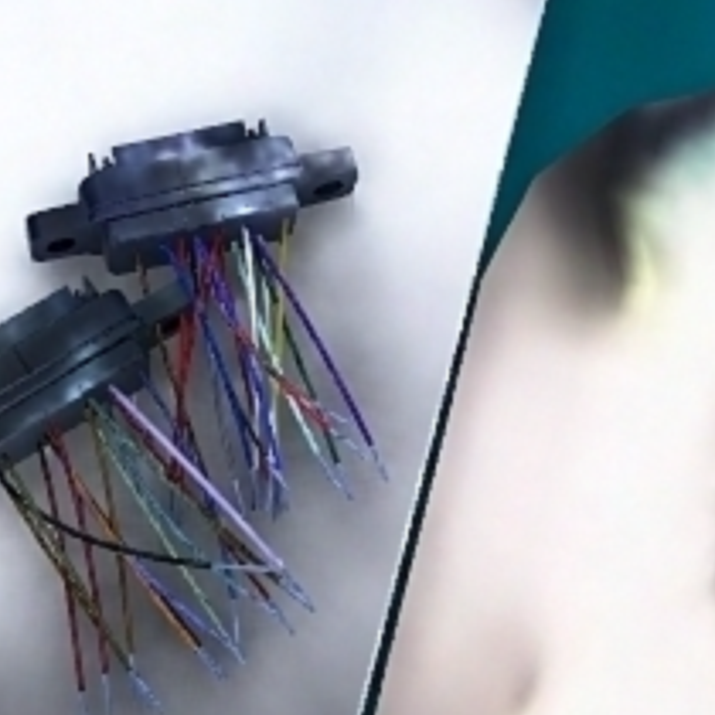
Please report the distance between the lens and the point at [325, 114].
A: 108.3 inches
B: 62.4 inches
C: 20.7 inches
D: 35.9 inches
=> C
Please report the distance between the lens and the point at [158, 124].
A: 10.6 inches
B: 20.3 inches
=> B
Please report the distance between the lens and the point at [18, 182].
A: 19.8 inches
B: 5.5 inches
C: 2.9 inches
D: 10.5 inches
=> A
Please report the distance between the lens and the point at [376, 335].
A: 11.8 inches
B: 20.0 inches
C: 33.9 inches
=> B
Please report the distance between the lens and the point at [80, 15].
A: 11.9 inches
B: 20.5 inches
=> B
